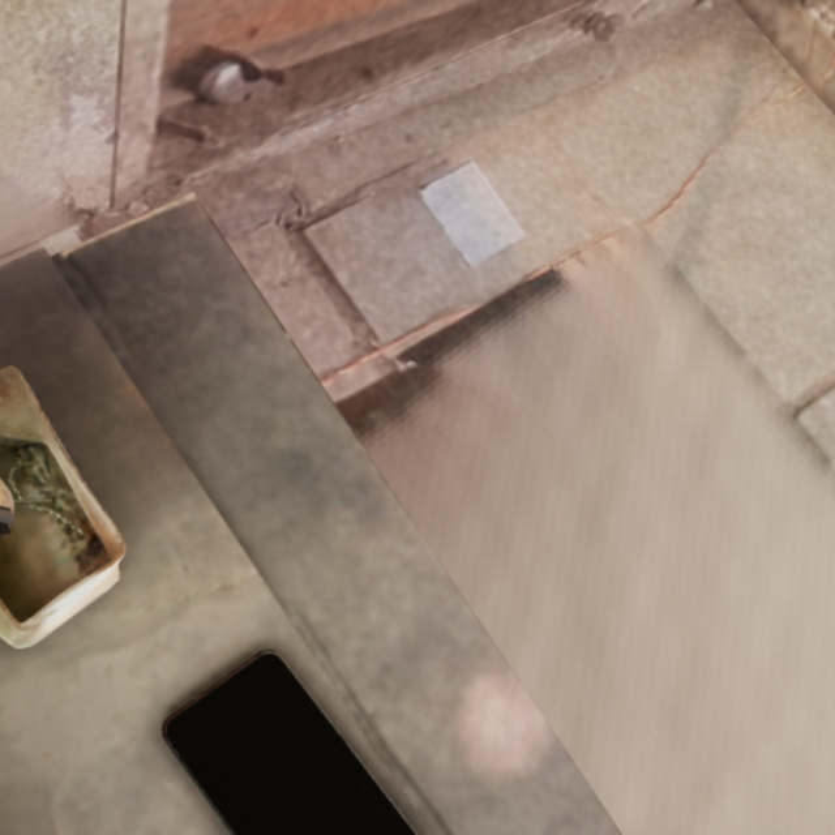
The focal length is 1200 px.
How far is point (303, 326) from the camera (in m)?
1.753
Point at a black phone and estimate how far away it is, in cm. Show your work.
Location: (242, 749)
Edge pixels: (224, 827), (342, 736)
Size in pixels = sqrt((342 - 224)**2 + (827 - 736)**2) = 149 px
Physical size ~ 8.0 cm
Depth = focal length * physical size / size in pixels = 1200 * 8.0 / 149 = 64.4 cm
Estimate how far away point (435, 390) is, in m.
1.748
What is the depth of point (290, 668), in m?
0.672
